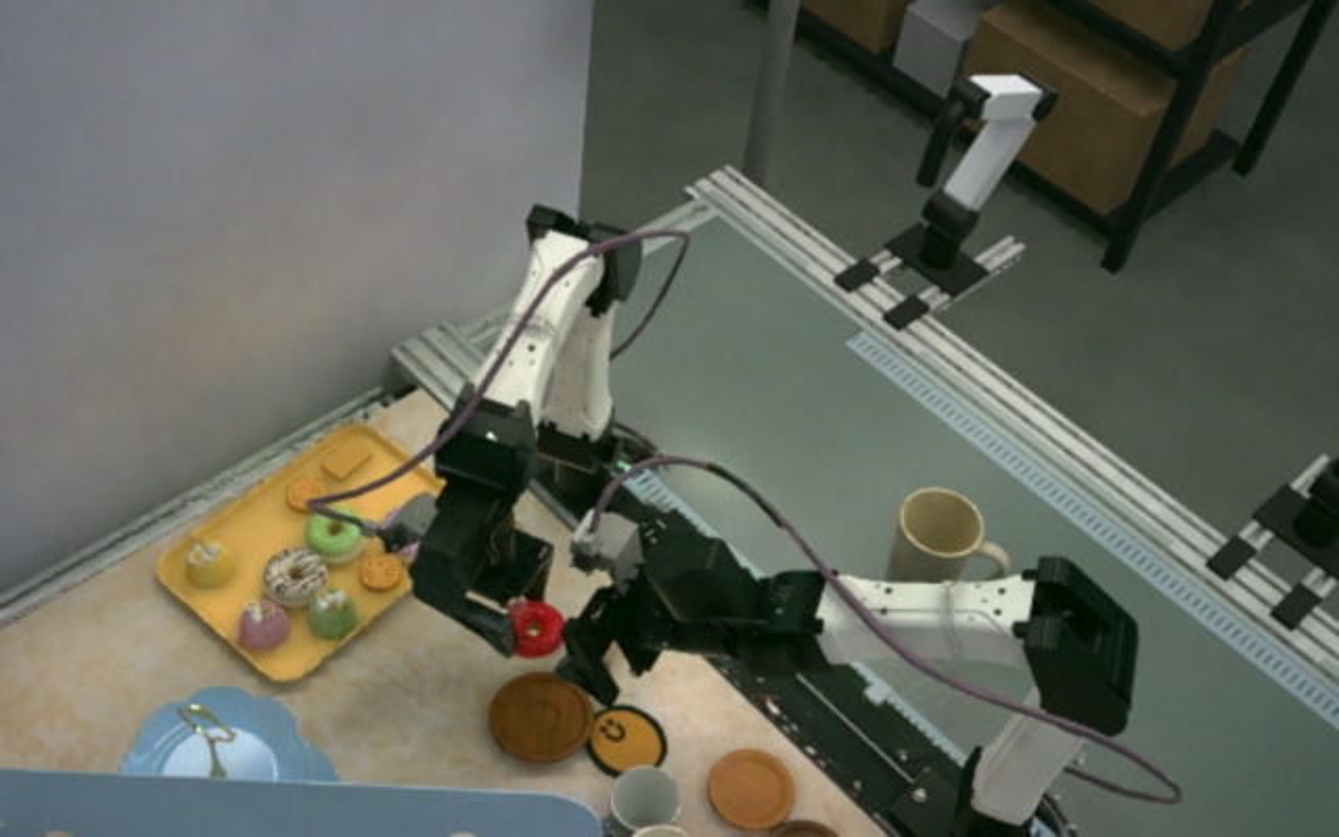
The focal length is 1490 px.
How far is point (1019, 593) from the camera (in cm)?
118.7
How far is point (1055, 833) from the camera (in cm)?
153.5
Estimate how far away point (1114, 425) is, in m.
2.963
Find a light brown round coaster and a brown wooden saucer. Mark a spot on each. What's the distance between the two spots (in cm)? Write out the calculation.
Light brown round coaster: at (743, 800), depth: about 151.6 cm
Brown wooden saucer: at (557, 733), depth: about 154.1 cm
Offset in the image plane: about 20.1 cm
Depth offset = 154.1 - 151.6 = 2.5 cm
Straight-line distance = sqrt(offset in the image plane^2 + depth offset^2) = sqrt(20.1^2 + 2.5^2) = 20.3 cm
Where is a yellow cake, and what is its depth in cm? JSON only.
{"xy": [208, 570], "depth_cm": 160.5}
